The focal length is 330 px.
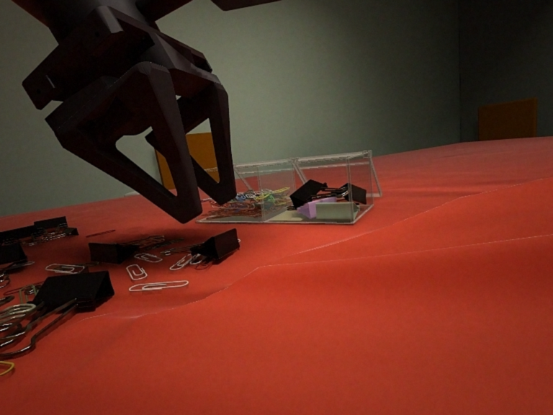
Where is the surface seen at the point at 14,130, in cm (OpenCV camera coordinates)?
(-133.7, -39.1, 167.8)

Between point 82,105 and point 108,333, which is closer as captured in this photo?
point 108,333

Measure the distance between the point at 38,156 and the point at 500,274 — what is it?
212.7cm

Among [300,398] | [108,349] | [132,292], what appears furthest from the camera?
[132,292]

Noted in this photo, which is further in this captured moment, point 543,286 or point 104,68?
point 104,68

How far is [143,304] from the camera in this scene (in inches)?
6.09

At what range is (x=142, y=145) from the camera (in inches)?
78.07

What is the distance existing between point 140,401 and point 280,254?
12.3cm

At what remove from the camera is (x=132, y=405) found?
0.286 ft

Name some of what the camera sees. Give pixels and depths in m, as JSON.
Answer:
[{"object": "black binder clip", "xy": [230, 239], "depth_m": 0.216}]

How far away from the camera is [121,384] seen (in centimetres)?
9.3

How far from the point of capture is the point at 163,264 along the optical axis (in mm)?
212

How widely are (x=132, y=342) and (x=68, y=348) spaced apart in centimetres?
3.4

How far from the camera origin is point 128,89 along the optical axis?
0.509 ft

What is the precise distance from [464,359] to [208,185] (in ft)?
0.621

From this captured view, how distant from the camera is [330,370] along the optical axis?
0.273ft

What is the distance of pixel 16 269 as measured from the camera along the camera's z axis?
242 mm

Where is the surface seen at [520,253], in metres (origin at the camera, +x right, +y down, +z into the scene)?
(0.073, 0.014, 0.099)
